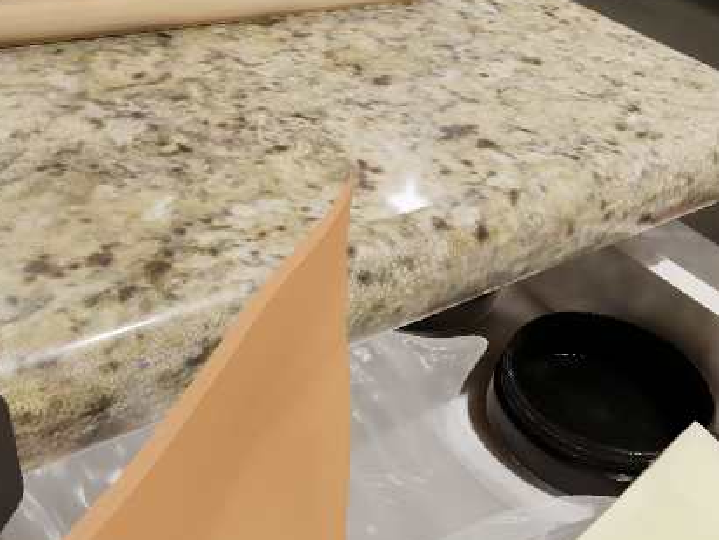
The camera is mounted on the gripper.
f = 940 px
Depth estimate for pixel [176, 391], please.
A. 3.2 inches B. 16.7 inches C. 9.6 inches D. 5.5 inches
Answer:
C.
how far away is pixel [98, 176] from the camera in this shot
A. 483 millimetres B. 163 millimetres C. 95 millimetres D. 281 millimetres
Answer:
D.
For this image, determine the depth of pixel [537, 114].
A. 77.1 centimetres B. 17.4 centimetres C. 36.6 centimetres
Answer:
C.
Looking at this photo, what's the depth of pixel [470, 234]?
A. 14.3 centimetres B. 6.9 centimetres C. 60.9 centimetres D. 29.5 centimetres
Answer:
D.
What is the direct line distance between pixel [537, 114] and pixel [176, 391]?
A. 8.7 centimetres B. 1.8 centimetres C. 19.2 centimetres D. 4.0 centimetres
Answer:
C.
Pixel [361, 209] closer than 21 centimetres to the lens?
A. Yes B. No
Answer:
B.
